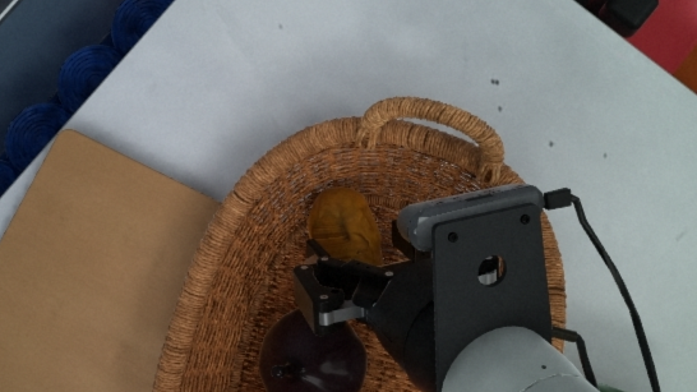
- Estimate the true distance between pixel (46, 221) and pixel (495, 356). Tell me briefly.
- roughly 0.435m
- Please identify which of pixel (46, 221) and pixel (464, 239) is nearest the camera. Tell me briefly.
- Pixel (464, 239) is nearer.
- From the camera, how far is the dark purple eggplant at (314, 369)? Tell me briefly.
- Roughly 0.706m from the viewpoint.
- Out of pixel (641, 44) and pixel (312, 210), which is closer in? Tell me briefly.
- Pixel (312, 210) sits closer.
- Depth to pixel (406, 351), please. Tell me briefly.
- I'd estimate 0.594m.
- I'm wondering how far pixel (406, 351) is from the dark purple eggplant at (314, 369). Tell me briefly.
- Roughly 0.131m.
- Under 0.4m from the camera, pixel (495, 356)?
- No
- Quick one: depth of pixel (169, 215)? Tell me briefly.
- 0.804m or so.
